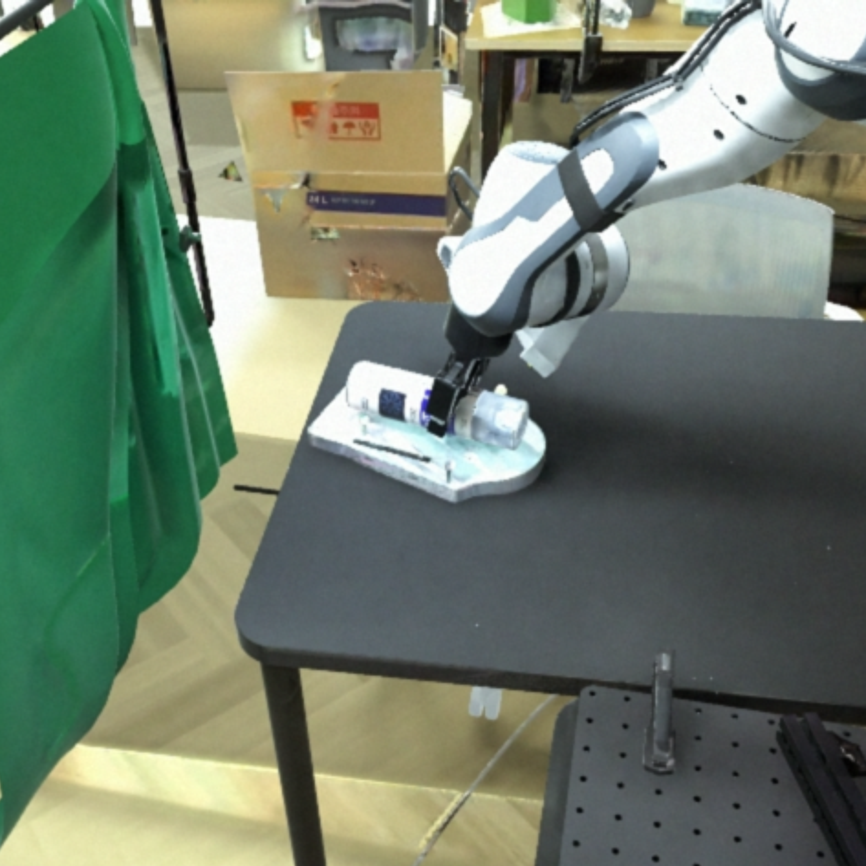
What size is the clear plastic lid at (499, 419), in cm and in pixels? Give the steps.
True size ≈ 5.8 cm
Edges: (493, 444), (505, 395)
Apparent size = √((505 − 493)² + (444 − 395)²) = 50 px
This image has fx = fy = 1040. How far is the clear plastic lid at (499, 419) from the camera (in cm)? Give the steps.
Depth = focal length × true size / apparent size = 1040 × 5.8 / 50 = 120.6 cm
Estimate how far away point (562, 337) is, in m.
1.093
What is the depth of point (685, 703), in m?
0.908
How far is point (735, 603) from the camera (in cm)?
102.4
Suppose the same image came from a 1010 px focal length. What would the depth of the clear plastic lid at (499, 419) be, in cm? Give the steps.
Depth = focal length × true size / apparent size = 1010 × 5.8 / 50 = 117.2 cm
